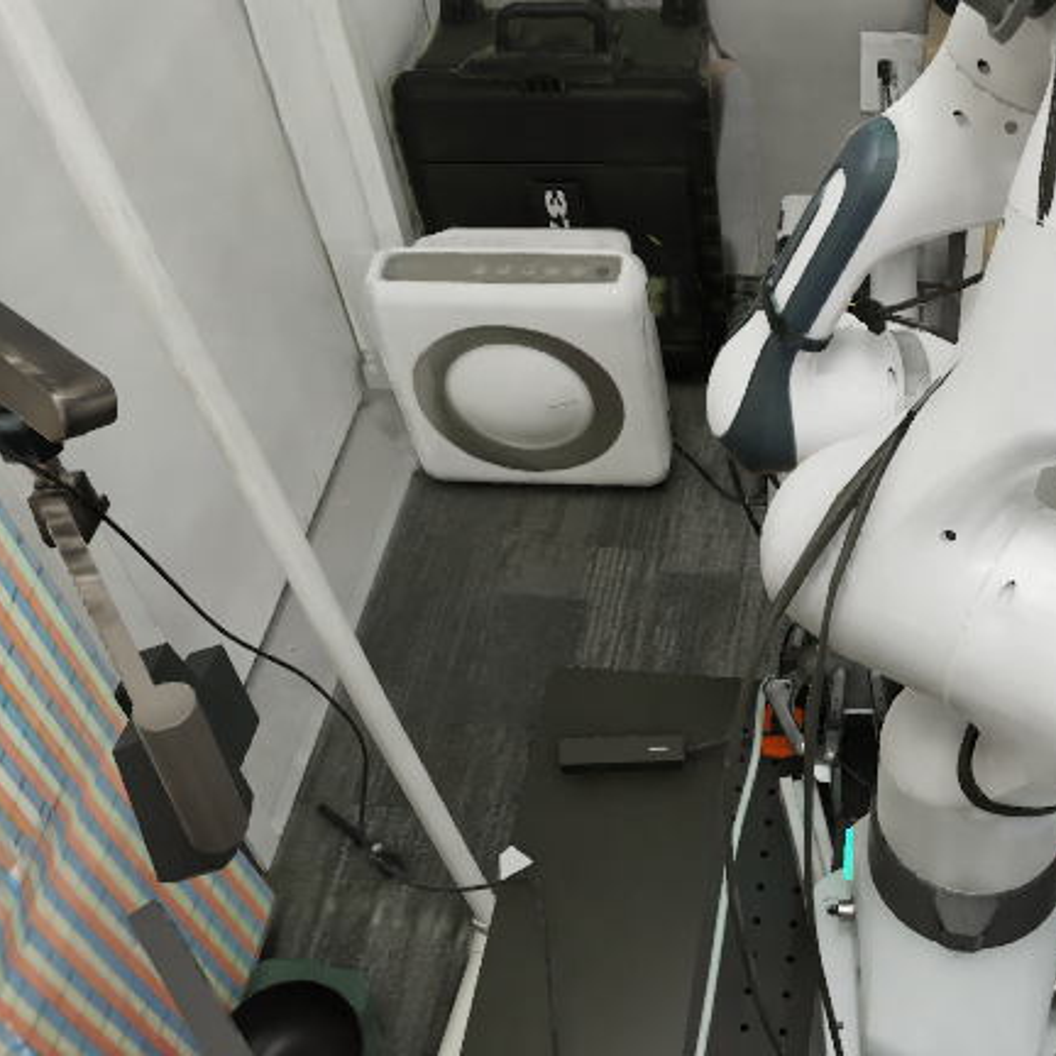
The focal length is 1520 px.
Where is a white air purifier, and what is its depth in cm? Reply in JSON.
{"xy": [561, 392], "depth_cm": 231.0}
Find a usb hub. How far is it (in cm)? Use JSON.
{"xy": [671, 751], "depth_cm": 113.5}
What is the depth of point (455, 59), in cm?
238.2
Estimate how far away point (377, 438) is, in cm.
265.5
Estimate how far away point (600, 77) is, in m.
2.279
